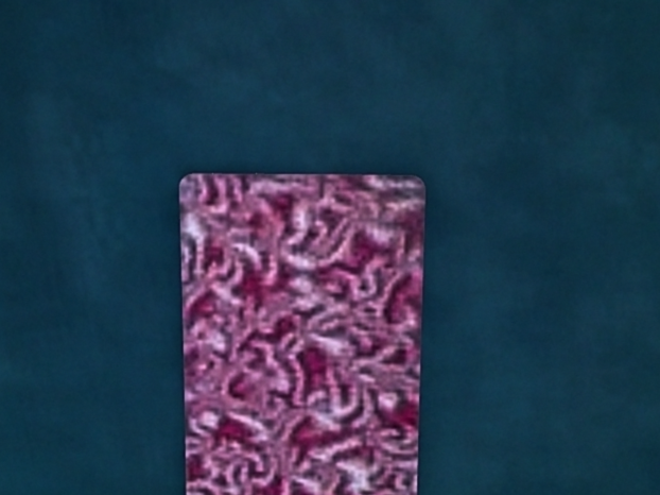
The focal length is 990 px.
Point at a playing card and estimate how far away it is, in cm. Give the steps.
Location: (307, 341)
Opposite edges: (183, 349), (420, 353)
Span in pixels = √((420 - 183)² + (353 - 349)²) = 237 px
Actual span ≈ 5.7 cm
Depth = focal length · actual span / span in pixels = 990 · 5.7 / 237 = 23.8 cm
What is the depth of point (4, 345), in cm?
24.2
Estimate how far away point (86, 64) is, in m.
0.228
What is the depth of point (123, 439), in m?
0.246
